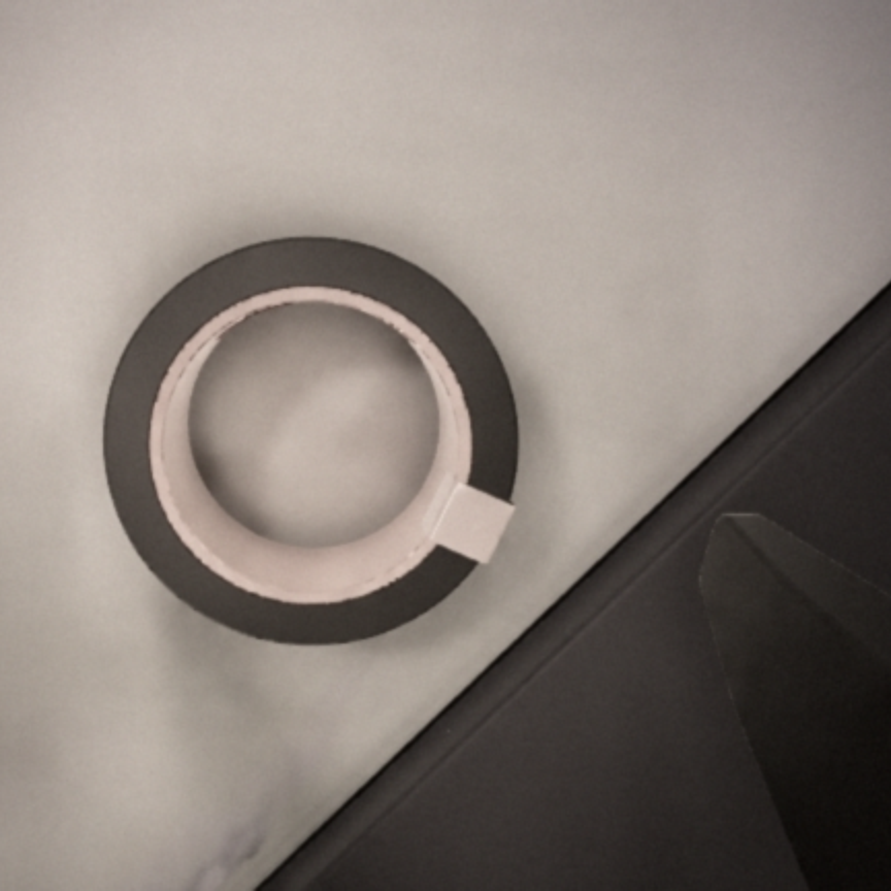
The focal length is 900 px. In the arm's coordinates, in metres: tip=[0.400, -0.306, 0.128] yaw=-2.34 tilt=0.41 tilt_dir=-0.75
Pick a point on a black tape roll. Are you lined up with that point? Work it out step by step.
Black tape roll: pixel (225, 287)
Spot straight below the gripper: (328, 482)
Error right in the picture: about -0.013 m
Error up in the picture: about 0.031 m
Picture right, in the arm's axes = (cos(yaw), sin(yaw)) = (cos(-2.34), sin(-2.34)) = (-0.696, -0.718)
Picture up, in the arm's axes = (-sin(yaw), cos(yaw)) = (0.718, -0.696)
Move = error right * picture right + error up * picture up = -0.013 * (-0.696, -0.718) + 0.031 * (0.718, -0.696) = (0.031, -0.012) m
Target = tip + move = (0.400, -0.306) + (0.031, -0.012) = (0.431, -0.318) m
Distance to move = sqrt(0.031^2 + (-0.012)^2) = 0.033 m
Lined up (within 0.02 m)? 0.033 >= 0.02, so no
